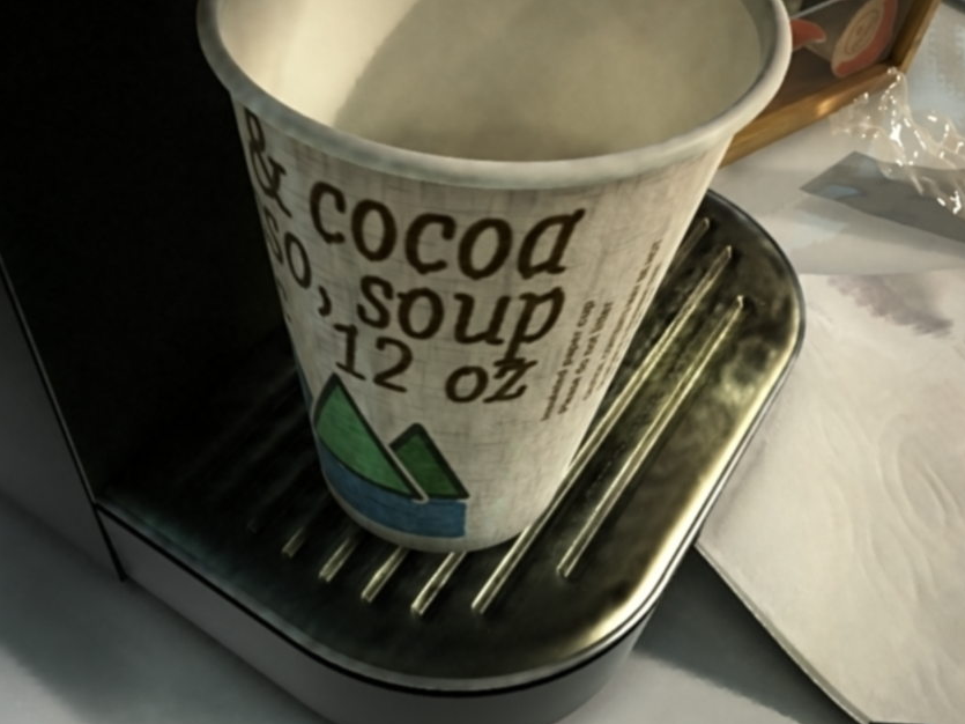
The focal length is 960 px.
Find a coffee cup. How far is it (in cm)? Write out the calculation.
Position in the image: (479, 267)
Opposite edges: (201, 45), (653, 295)
Apparent span = sqrt((653 - 201)**2 + (295 - 45)**2) = 517 px
Physical span ~ 7.9 cm
Distance from the camera = focal length * physical span / apparent span = 960 * 7.9 / 517 = 14.7 cm
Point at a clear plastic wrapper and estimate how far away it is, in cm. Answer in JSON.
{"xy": [930, 184], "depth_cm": 33.9}
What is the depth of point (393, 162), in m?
0.120
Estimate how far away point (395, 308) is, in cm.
14.7
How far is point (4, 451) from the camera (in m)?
0.246
